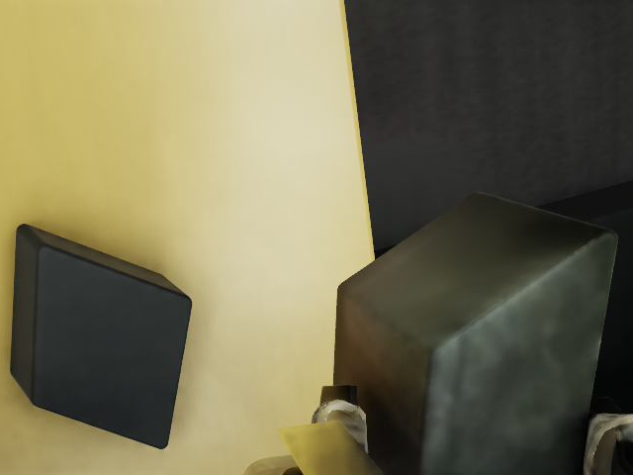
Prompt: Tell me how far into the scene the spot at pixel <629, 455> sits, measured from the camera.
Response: 0.136 m

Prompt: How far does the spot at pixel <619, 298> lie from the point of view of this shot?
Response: 1.173 m

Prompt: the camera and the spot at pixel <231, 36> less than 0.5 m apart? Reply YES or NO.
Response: YES

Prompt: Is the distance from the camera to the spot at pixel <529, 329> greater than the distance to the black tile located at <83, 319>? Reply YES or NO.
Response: NO

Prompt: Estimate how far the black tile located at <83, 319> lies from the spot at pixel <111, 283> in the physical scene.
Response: 0.012 m

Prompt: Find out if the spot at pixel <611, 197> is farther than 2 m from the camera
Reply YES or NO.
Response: NO

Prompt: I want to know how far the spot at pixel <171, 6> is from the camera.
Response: 0.232 m

